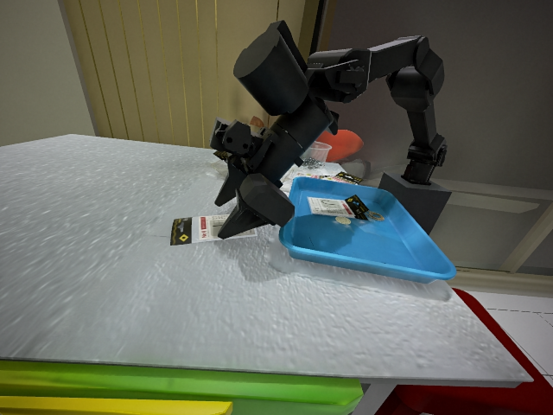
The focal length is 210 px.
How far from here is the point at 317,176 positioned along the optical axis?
0.557 m

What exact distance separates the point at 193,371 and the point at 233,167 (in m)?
0.255

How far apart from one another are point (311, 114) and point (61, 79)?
98.0 cm

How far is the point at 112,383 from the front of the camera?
0.496ft

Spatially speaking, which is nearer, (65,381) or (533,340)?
(65,381)

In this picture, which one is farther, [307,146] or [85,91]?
[85,91]

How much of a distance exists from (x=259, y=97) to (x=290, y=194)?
0.641ft

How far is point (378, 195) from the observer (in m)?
0.464

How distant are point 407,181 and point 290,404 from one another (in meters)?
0.679

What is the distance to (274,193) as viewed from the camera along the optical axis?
0.213 m

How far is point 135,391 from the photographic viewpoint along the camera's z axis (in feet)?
0.491

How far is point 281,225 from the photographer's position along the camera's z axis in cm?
23.2

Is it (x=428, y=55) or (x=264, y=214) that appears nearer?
(x=264, y=214)

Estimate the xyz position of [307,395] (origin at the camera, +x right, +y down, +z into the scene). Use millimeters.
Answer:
(23, 142, 157)

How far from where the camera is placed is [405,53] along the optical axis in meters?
0.316

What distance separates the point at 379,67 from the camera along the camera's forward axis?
294 millimetres

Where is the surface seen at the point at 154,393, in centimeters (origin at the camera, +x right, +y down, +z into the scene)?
(-8.9, 13.5, 15.1)
